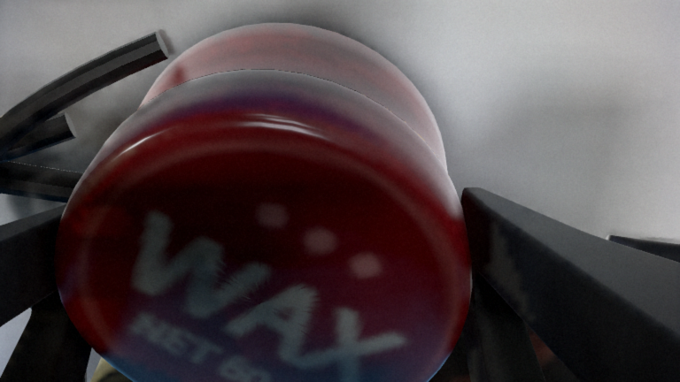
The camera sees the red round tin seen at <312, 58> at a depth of 90 mm.
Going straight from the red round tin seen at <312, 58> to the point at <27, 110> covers 45 mm.
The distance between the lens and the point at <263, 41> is 94 mm.
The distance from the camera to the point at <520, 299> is 73 mm.
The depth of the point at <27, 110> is 101 mm.
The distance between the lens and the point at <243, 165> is 77 mm.
